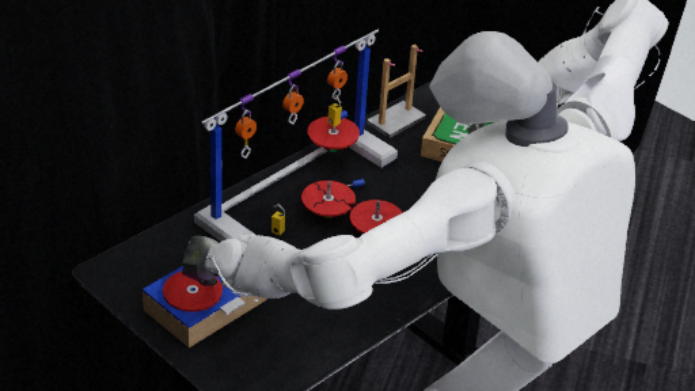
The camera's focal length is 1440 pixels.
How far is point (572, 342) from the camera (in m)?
2.894
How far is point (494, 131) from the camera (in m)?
2.843
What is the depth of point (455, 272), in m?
2.935
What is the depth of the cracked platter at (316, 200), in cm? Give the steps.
Actual span ≈ 12.4 cm
Opposite edges: (301, 198), (355, 198)
Span in pixels = 355 - 301 = 54 px
Distance from the camera = focal length × actual span / span in pixels = 1440 × 12.4 / 54 = 330.7 cm
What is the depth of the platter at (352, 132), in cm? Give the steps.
Actual span ≈ 12.3 cm
Opposite edges: (308, 133), (359, 133)
Span in pixels = 359 - 308 = 51 px
Distance from the camera = focal length × actual span / span in pixels = 1440 × 12.3 / 51 = 347.3 cm
